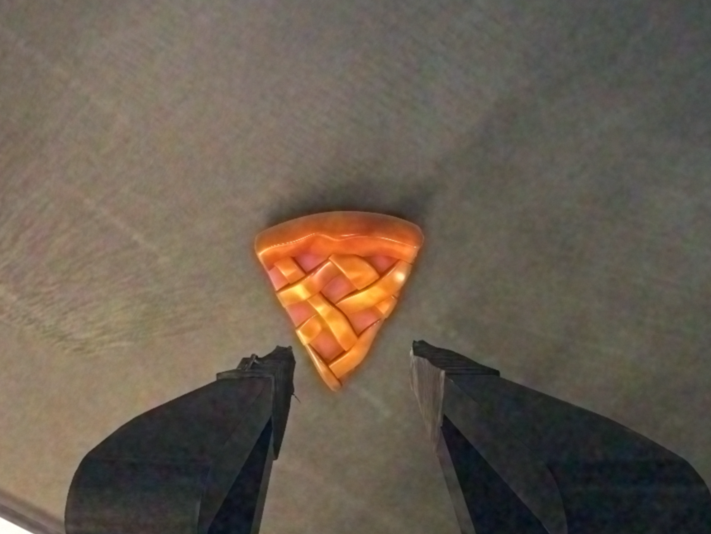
From the look of it, the pie at 331,253 is 0.181 metres from the camera.
From the look of it, point 361,443 is 0.239 metres from the camera.
From the look of it, point 380,94 is 0.175 metres from the camera.
From the look of it, point 341,423 is 0.233 metres from the camera.
From the look of it, point 37,102 is 0.167 metres from the camera.
From the look of it, point 194,96 is 0.170 metres from the camera.
Measured from the camera, point 79,45 is 0.161 metres away.
